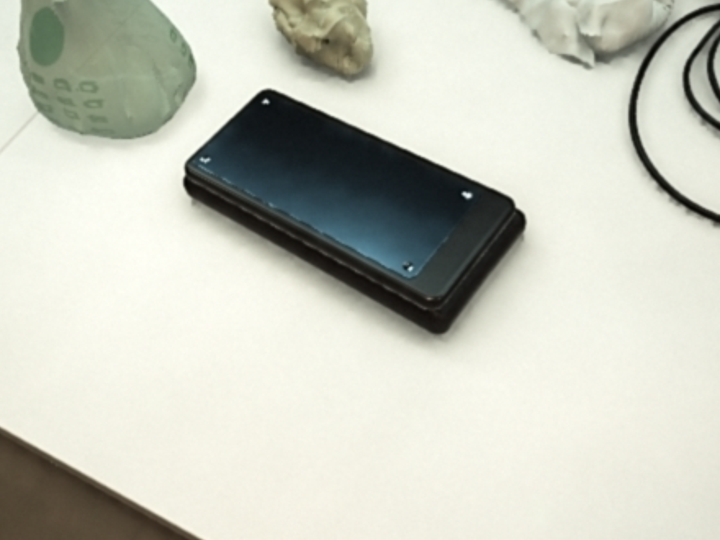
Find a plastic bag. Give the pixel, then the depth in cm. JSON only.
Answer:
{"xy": [128, 51], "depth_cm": 40.7}

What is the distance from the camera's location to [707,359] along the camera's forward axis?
34.0cm

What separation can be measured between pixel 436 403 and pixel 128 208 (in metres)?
0.216

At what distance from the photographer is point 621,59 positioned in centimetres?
46.3

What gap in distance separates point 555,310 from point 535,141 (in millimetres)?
115

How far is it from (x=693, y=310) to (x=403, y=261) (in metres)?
0.141

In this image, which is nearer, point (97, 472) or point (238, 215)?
point (97, 472)

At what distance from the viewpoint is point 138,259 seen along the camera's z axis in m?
0.394

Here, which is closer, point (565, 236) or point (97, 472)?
point (97, 472)

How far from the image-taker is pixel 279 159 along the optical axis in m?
0.395

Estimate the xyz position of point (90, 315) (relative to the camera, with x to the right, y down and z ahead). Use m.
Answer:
(-0.146, 0.025, 0.373)

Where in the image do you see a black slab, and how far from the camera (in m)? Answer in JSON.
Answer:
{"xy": [290, 180], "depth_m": 0.386}

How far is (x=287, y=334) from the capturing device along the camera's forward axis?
1.180 ft

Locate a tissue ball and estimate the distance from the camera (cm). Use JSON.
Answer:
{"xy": [594, 0], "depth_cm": 45.7}

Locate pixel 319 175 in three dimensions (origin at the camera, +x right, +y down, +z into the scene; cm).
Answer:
(-2.2, -4.9, 38.6)

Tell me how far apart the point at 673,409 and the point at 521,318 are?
7.9cm

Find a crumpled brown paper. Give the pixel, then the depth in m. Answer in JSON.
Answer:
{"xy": [315, 31], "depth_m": 0.459}

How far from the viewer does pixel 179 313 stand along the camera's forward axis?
1.217ft

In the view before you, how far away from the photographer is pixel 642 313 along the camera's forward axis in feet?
1.169

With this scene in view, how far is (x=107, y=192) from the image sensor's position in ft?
1.396

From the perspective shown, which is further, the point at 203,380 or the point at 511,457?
the point at 203,380
